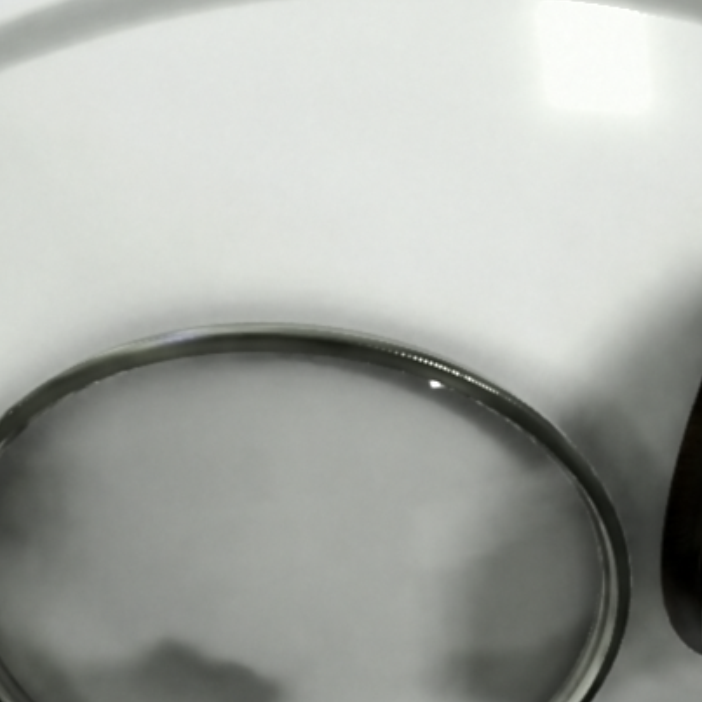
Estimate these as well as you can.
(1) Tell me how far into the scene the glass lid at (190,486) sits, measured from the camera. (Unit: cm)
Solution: 10.9
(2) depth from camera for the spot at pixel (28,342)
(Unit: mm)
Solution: 118
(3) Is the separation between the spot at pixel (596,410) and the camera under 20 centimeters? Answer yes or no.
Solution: yes
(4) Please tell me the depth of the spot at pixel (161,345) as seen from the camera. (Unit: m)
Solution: 0.105
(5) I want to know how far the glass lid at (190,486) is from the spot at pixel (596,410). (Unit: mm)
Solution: 104
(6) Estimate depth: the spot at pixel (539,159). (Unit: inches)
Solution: 4.5
